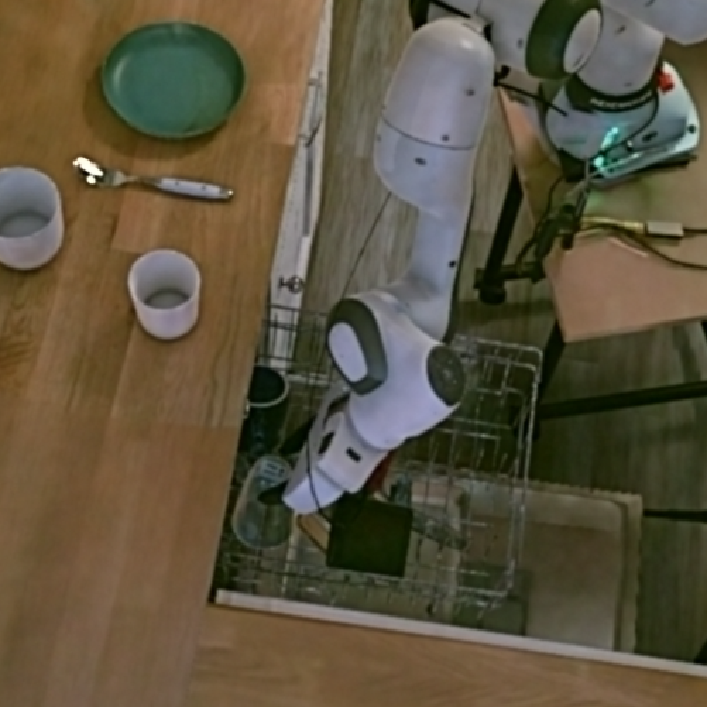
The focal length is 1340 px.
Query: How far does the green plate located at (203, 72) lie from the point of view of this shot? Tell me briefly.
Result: Estimated at 1.82 meters.
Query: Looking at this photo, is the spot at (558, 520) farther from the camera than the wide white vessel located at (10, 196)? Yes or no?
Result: Yes.
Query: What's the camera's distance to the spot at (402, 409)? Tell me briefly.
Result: I'd estimate 1.52 meters.
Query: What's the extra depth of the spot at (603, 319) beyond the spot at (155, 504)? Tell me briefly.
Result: Roughly 0.31 meters.
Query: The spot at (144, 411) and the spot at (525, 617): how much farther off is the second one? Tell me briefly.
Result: 0.55 meters more distance.
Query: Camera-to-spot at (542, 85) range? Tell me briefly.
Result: Maybe 2.00 meters.
